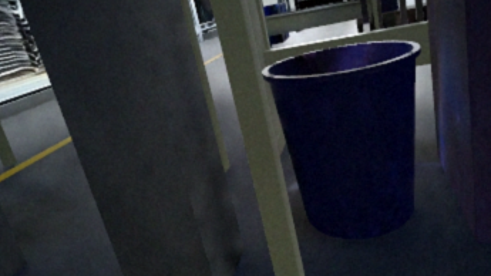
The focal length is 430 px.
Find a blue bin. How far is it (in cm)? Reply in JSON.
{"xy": [356, 94], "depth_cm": 60.0}
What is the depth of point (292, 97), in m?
0.641
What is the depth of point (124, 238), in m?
0.609
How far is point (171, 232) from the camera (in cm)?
59.0
